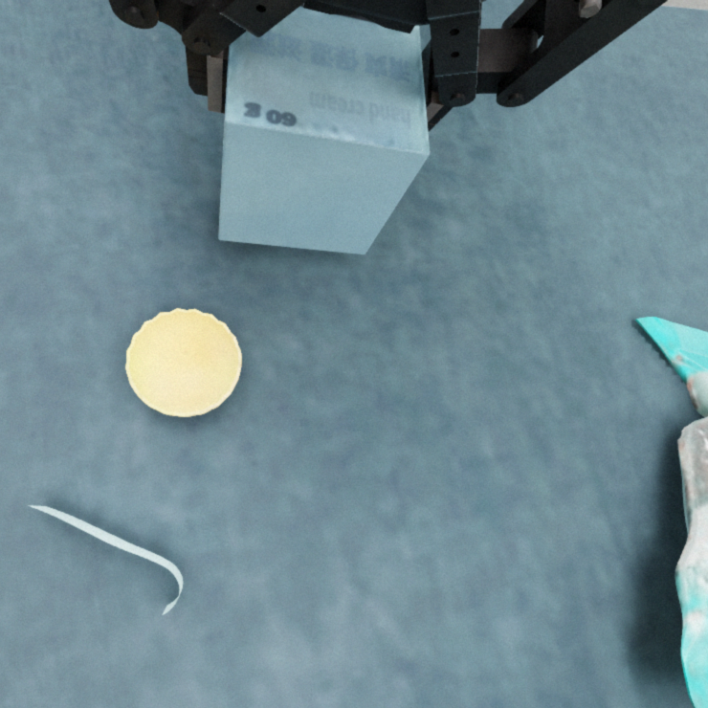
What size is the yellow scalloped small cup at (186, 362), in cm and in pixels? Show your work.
True span ≈ 4.7 cm
Opposite edges: (126, 359), (241, 366)
Span in pixels = √((241 - 126)² + (366 - 359)²) = 115 px
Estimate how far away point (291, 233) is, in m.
0.199
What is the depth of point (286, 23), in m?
0.156
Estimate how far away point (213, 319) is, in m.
0.201
